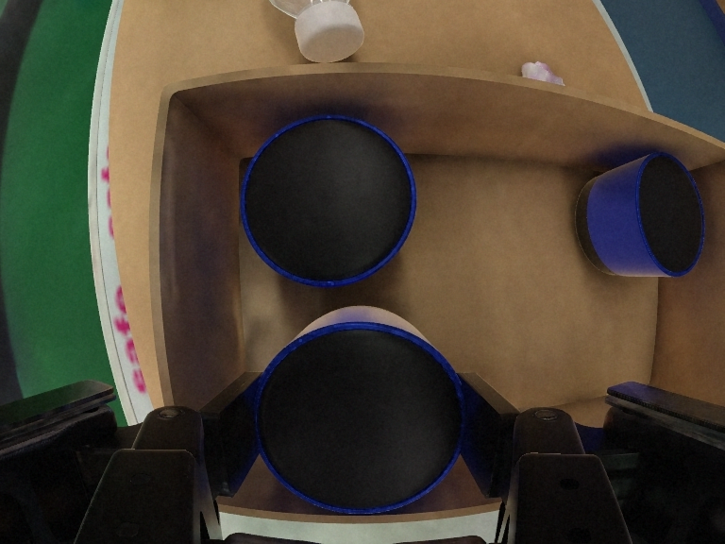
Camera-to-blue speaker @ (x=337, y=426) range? approx. 8.3 cm
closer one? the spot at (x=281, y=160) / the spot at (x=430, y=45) the spot at (x=281, y=160)
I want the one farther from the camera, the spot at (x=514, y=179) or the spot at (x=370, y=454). the spot at (x=514, y=179)
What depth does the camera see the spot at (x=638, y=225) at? approx. 11.0 cm
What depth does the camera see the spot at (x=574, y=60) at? approx. 16.8 cm
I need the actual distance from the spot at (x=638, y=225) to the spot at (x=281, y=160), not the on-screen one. approx. 14.4 cm
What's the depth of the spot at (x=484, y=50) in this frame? approx. 16.8 cm
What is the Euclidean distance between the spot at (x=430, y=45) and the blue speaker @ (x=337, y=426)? approx. 19.8 cm
